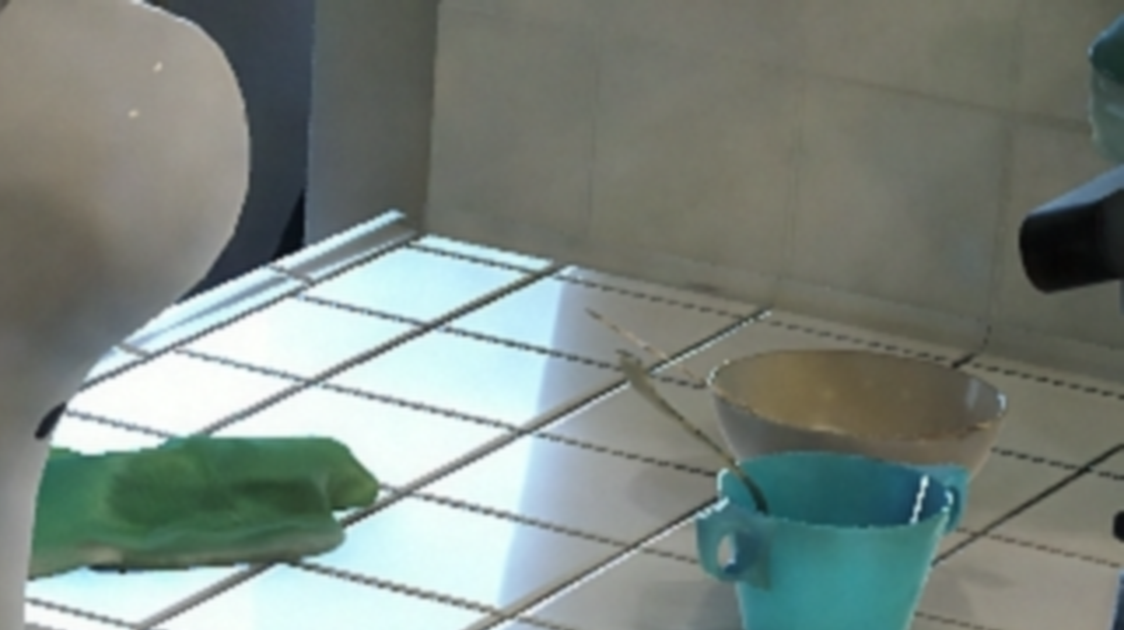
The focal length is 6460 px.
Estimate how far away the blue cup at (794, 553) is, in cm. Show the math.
Actual size ≈ 10.2 cm
Endpoints: (696, 543), (931, 568)
Size in the image = sqrt((931 - 696)^2 + (568 - 543)^2) = 236 px
Distance = focal length * actual size / size in the image = 6460 * 10.2 / 236 = 279.2 cm
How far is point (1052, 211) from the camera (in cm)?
229.4
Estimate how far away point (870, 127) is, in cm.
307.6
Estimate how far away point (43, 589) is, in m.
2.700
